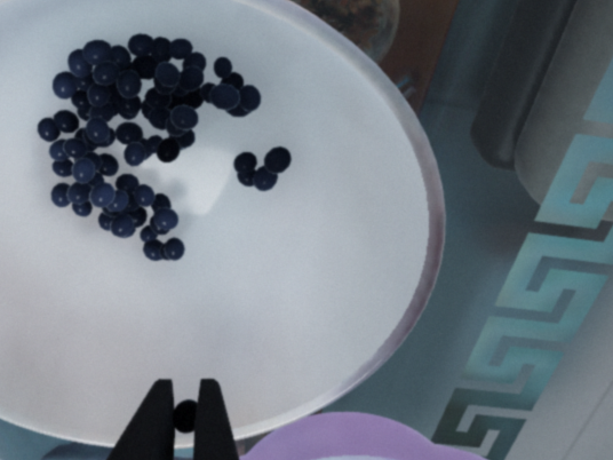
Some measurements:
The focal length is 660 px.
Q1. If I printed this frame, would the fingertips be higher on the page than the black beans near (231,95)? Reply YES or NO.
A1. NO

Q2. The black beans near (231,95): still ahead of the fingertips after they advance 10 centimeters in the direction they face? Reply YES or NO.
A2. NO

